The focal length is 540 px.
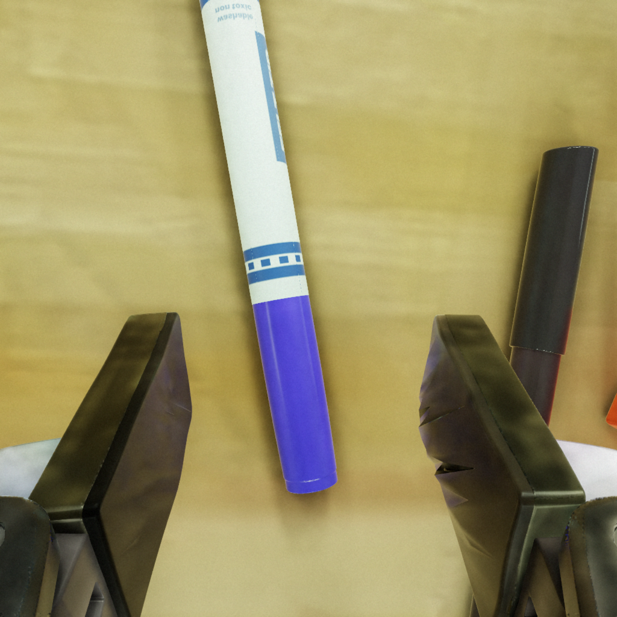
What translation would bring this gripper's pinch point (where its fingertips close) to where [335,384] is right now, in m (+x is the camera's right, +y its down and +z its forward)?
(0.009, 0.011, 0.052)

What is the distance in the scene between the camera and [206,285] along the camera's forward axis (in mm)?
136

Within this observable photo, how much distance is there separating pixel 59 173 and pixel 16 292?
0.030m

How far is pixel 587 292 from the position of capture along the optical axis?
0.504ft

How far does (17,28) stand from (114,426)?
4.63 inches

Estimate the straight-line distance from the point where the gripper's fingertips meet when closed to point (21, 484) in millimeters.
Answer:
44

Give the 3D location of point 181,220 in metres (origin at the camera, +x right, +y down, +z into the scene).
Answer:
(-0.032, -0.022, 0.136)

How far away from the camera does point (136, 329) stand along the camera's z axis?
0.258 feet

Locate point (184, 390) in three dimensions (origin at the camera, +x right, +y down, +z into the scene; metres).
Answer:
(-0.020, 0.013, 0.088)

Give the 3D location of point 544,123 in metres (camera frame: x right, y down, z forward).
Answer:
(0.067, -0.052, 0.154)

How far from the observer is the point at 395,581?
0.463 ft

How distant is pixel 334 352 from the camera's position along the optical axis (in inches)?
5.54

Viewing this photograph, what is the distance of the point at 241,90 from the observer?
4.91 inches

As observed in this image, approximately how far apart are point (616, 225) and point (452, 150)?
53 mm

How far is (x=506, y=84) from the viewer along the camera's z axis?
15.2 centimetres

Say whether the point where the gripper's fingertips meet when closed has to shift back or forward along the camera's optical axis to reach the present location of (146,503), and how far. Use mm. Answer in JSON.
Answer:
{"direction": "back", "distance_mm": 22}

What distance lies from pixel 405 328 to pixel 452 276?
1.9 cm

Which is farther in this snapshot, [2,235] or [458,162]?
[458,162]

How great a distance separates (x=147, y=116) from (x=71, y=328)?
5.5cm

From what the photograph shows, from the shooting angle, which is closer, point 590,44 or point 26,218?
point 26,218

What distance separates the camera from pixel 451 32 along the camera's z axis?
150mm

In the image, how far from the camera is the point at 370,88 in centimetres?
14.5

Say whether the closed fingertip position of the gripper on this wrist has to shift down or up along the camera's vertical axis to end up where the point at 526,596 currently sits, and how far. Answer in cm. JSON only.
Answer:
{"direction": "down", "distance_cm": 2.0}

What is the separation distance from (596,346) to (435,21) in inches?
3.95
